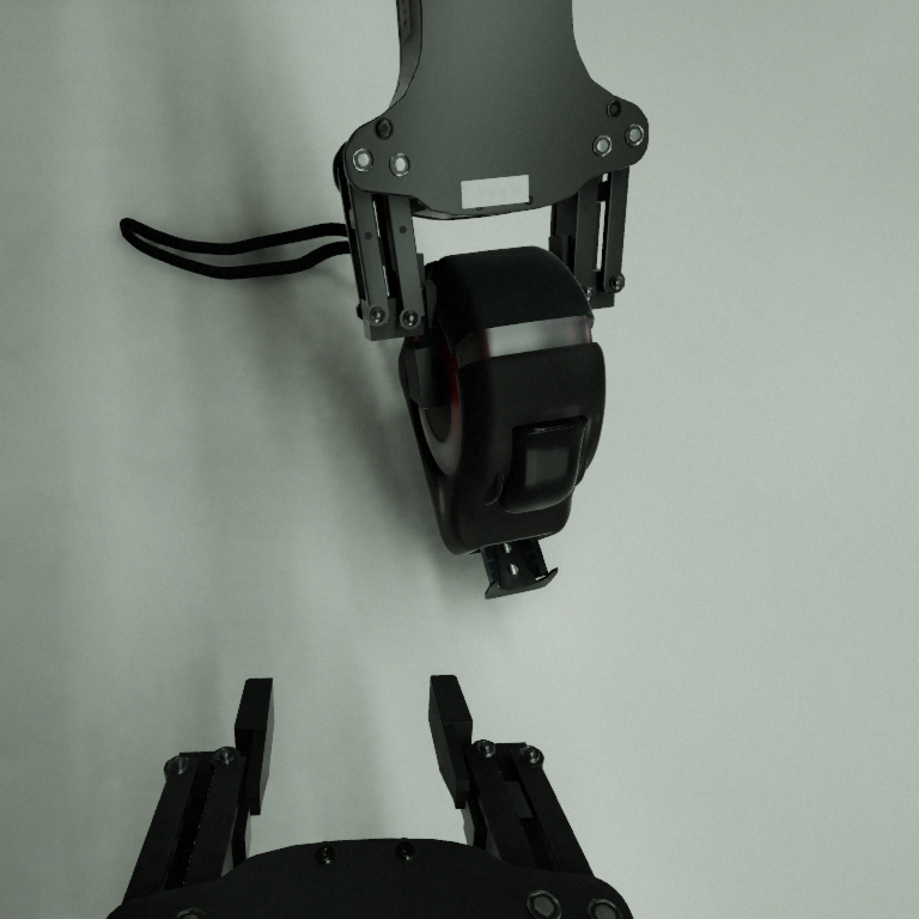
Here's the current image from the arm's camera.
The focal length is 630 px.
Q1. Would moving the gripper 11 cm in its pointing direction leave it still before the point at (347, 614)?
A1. no

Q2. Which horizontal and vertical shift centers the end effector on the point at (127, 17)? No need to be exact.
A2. The move is 12 cm to the left and 25 cm up.

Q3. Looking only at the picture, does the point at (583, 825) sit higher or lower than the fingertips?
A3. The point at (583, 825) is lower in the picture.

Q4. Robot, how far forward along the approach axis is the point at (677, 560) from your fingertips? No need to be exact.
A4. Around 8 cm to go.

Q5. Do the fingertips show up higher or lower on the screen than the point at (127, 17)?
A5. The fingertips are lower in the image.

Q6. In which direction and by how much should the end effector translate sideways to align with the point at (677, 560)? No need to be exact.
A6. My estimate is 14 cm to the right.

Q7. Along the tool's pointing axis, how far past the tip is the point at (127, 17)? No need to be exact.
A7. 30 cm along the approach axis.

